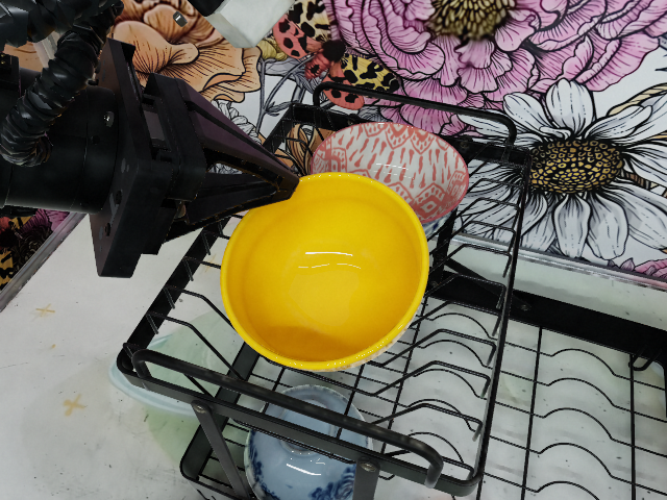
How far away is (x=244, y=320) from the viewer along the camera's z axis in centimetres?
27.8

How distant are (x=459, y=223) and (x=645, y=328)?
0.843 ft

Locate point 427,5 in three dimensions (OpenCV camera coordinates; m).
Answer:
(0.090, -0.234, 0.499)

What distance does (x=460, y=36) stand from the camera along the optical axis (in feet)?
1.677

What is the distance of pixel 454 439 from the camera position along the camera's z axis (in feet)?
1.674

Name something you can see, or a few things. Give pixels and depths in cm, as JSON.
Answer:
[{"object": "yellow bowl", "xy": [347, 305], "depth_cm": 31.4}, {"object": "black dish rack", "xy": [528, 307], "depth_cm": 54.0}]

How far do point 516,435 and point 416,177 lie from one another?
27.9 cm

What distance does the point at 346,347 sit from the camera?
293 millimetres

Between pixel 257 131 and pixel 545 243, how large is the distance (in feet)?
1.322

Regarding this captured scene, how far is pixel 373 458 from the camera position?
257 mm

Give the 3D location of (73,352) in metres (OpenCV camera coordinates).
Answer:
(-0.287, 0.113, 0.574)

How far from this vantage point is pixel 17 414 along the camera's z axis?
1.739 ft

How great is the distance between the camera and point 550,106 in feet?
1.750

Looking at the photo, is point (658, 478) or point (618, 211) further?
point (618, 211)

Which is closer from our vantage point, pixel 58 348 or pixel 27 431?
pixel 27 431

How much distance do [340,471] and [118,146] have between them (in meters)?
0.324

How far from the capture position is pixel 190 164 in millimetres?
205

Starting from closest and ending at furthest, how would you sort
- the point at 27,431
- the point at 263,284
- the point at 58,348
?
the point at 263,284
the point at 27,431
the point at 58,348
